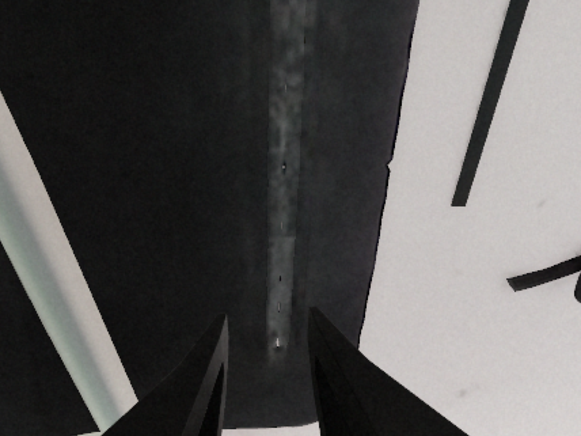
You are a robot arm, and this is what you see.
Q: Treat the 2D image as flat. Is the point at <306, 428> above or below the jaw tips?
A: Below.
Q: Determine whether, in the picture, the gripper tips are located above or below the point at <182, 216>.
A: Below.
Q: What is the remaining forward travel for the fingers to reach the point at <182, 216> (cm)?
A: 7.8 centimetres.
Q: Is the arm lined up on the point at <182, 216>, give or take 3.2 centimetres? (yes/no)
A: No.
